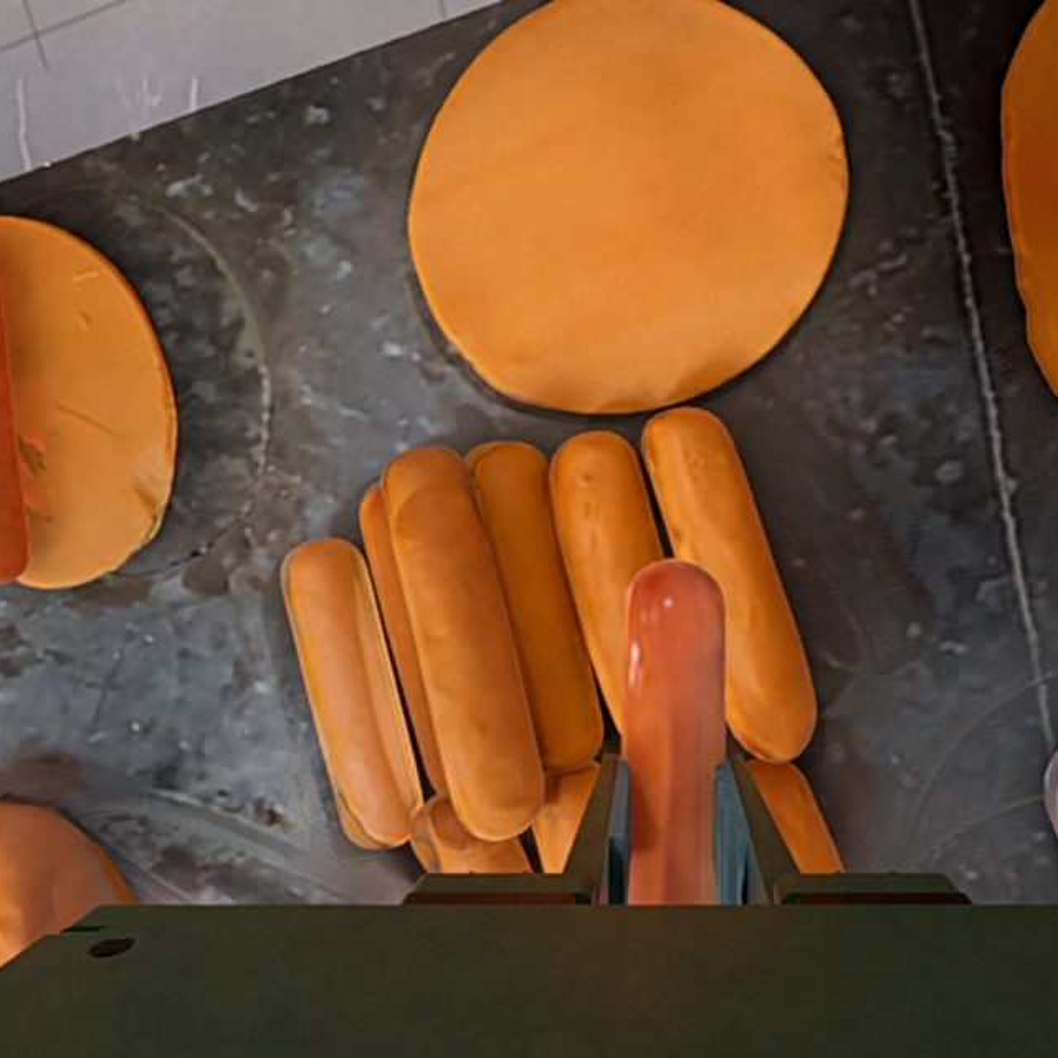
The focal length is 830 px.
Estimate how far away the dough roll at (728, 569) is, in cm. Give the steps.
Actual size: about 12.2 cm
Endpoints: (677, 408), (788, 760)
Apparent size = sqrt((788 - 677)^2 + (760 - 408)^2) = 369 px
Distance from the camera = focal length * actual size / apparent size = 830 * 12.2 / 369 = 27.4 cm
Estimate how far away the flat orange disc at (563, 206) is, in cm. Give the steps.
Actual size: about 14.6 cm
Endpoints: (409, 206), (845, 206)
Apparent size = 845 - 409 = 436 px
Distance from the camera = focal length * actual size / apparent size = 830 * 14.6 / 436 = 27.8 cm
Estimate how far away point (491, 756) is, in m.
0.265
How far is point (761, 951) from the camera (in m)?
0.095
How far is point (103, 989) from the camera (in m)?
0.087
